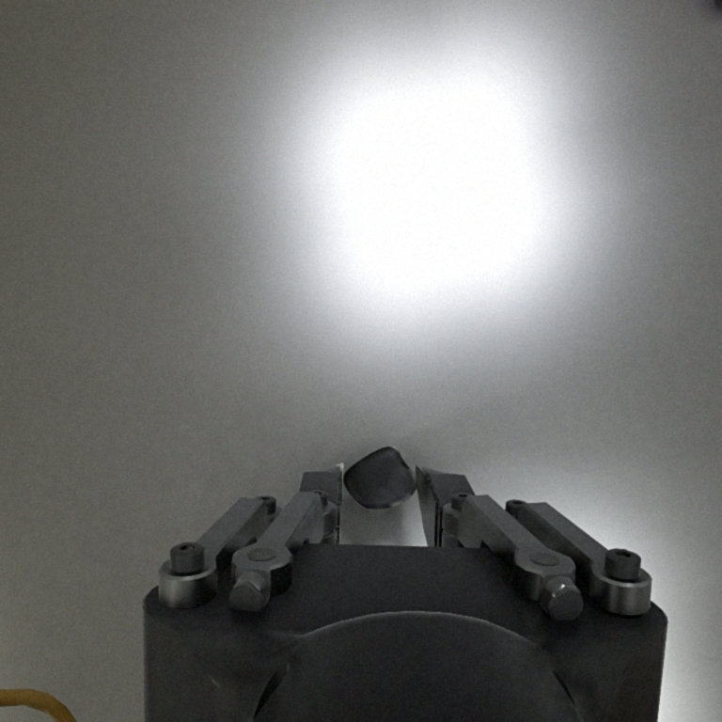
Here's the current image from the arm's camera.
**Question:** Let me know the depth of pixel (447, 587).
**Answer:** 123mm

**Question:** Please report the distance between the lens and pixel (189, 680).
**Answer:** 105mm

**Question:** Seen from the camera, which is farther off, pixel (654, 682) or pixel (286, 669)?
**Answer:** Pixel (654, 682)

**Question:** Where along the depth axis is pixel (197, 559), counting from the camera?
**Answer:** 114mm

